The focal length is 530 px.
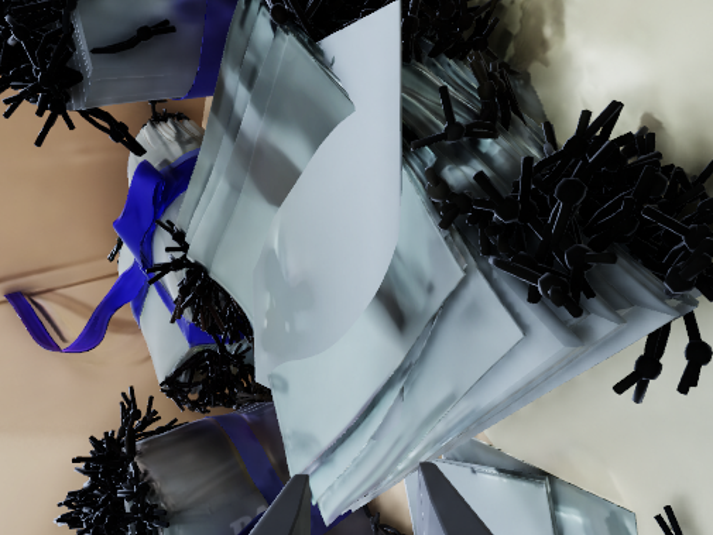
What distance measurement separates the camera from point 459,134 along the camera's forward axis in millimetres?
212

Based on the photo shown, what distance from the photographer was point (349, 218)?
0.243 m

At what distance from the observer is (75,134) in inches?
21.22

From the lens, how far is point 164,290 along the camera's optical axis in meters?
0.510

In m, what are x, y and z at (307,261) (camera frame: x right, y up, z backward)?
(-0.025, 0.003, -0.276)

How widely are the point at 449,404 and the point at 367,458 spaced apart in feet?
0.217

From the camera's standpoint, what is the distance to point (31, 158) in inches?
20.98

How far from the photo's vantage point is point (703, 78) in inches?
8.78

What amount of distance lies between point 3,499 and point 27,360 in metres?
0.145

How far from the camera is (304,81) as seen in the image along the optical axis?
246 millimetres

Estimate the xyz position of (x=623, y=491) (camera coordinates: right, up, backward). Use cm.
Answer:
(14.9, -12.4, -29.4)

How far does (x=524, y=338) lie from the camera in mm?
181
